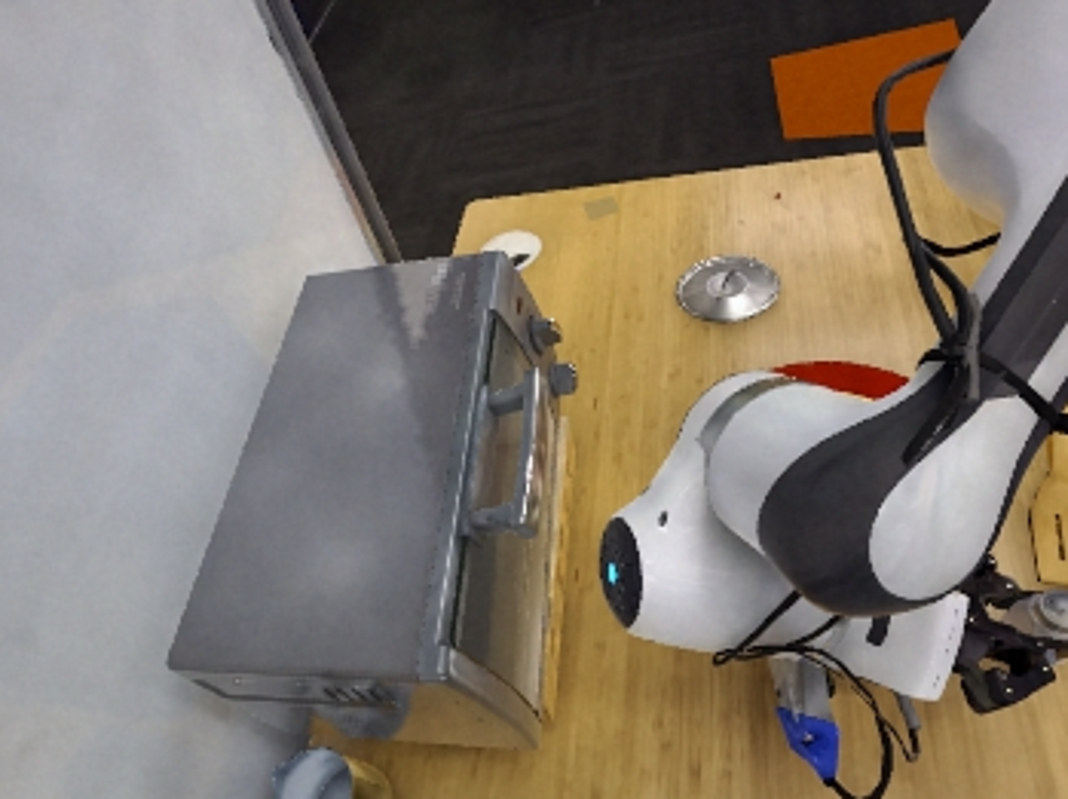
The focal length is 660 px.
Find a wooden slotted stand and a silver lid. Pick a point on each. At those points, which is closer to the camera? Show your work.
Wooden slotted stand: pixel (558, 506), depth ≈ 63.7 cm
Silver lid: pixel (742, 277), depth ≈ 82.0 cm
Comparison: 63.7 < 82.0
Answer: wooden slotted stand
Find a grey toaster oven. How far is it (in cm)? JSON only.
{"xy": [411, 564], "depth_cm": 42.8}
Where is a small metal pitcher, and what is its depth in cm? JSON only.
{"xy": [338, 797], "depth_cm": 60.1}
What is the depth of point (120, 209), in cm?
50.0
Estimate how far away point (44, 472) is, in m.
0.43
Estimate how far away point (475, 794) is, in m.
0.57
